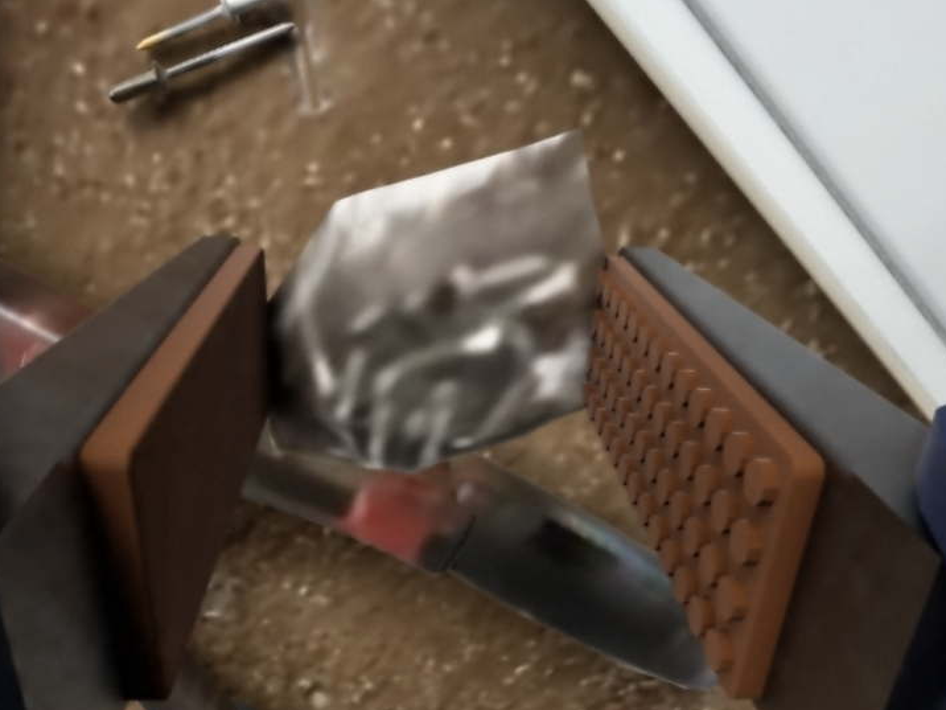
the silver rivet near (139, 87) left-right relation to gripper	Left.
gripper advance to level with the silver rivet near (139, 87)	77 millimeters.
